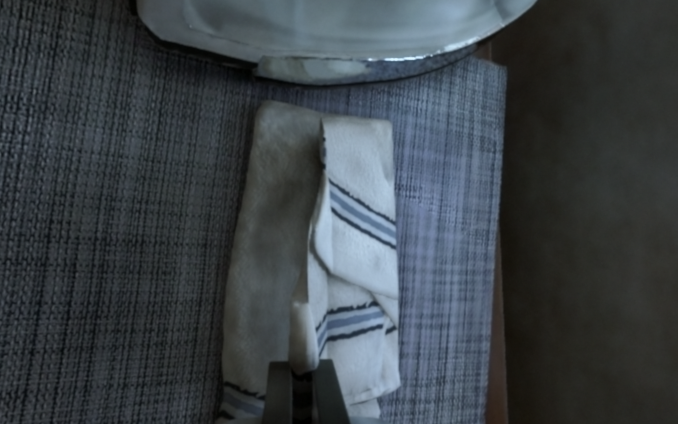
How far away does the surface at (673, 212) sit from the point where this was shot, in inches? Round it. 10
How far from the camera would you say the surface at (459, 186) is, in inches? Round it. 9
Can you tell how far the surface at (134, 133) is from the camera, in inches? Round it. 5
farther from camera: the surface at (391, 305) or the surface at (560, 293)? surface at (560, 293)
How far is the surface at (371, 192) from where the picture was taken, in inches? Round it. 7
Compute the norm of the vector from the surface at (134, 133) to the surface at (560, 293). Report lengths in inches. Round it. 13
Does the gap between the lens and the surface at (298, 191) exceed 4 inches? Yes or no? Yes
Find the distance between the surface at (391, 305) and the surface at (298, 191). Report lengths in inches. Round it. 4
